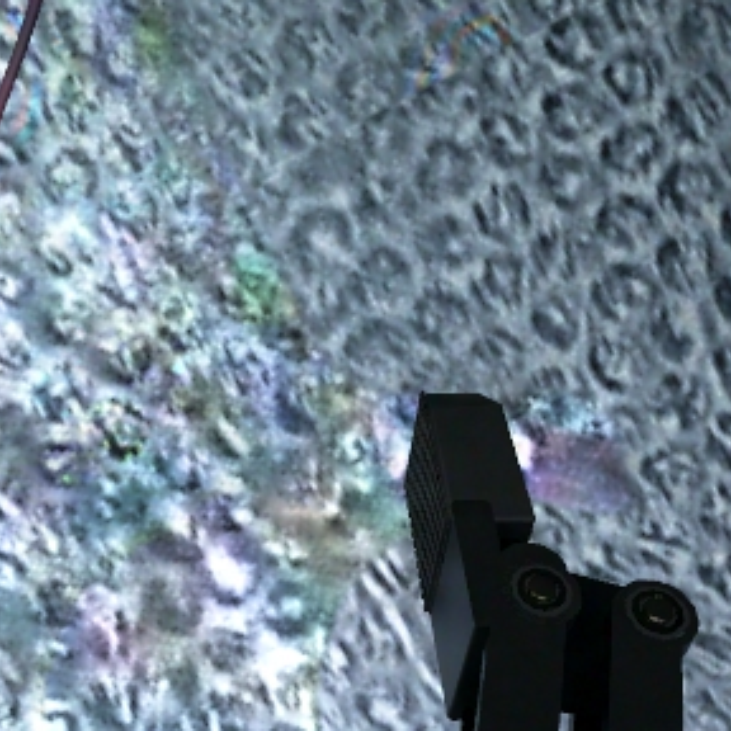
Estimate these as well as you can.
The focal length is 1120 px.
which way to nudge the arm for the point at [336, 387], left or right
right
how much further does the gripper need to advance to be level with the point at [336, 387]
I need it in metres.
0.061 m
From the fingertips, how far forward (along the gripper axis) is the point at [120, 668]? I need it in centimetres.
2.4 cm
